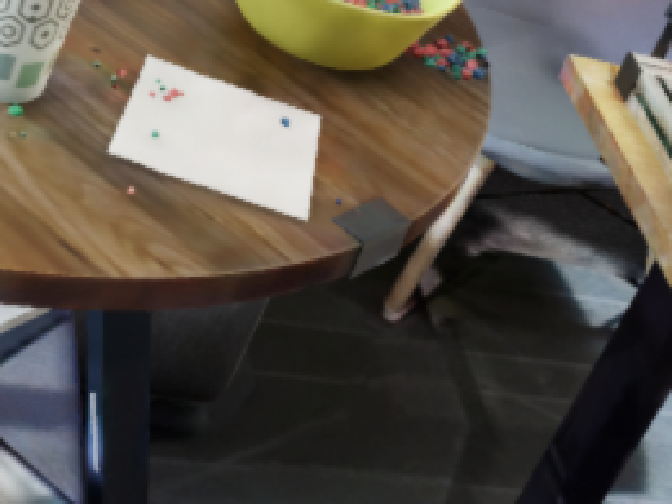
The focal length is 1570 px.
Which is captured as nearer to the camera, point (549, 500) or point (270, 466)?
point (549, 500)

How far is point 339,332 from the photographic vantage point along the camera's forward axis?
264.3cm

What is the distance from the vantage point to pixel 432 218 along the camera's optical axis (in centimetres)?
102.7

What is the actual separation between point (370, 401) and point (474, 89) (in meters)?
1.415

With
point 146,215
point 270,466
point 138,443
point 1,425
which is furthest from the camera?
point 270,466

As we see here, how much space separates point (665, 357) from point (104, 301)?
741 mm

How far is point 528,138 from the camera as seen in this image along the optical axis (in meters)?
2.592

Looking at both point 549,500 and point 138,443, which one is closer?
point 138,443

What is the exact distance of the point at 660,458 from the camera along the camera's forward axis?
266.2 centimetres

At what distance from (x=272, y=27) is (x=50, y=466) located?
45.6 centimetres

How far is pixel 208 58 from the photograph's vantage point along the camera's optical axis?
105.9 cm

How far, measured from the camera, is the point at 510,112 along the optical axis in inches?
104.51

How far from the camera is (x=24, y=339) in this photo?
1.438 meters

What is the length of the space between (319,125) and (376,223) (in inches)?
3.89

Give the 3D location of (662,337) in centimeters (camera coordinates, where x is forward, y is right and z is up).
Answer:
(144.0, 30.4, -7.9)

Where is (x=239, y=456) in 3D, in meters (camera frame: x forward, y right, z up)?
(2.324, -0.143, -0.301)

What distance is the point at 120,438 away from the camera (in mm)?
1178
